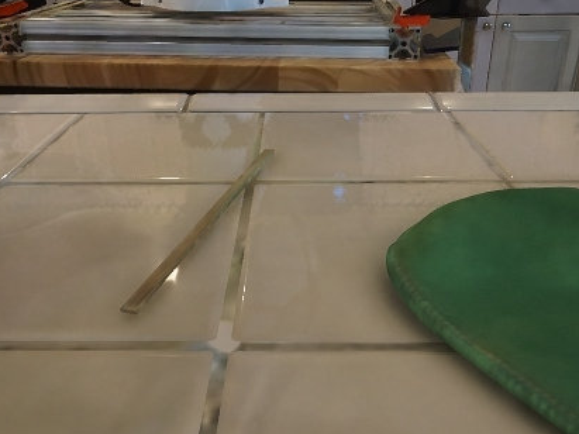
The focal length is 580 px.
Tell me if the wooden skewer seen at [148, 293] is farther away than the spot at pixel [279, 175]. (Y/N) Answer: N
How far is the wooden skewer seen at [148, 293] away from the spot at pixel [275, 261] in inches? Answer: About 1.7 inches
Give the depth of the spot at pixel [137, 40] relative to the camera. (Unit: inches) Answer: About 27.0 inches
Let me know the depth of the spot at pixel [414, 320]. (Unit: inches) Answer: About 6.4 inches
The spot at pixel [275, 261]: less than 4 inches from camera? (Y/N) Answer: N
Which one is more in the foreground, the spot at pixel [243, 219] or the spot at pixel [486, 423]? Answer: The spot at pixel [486, 423]
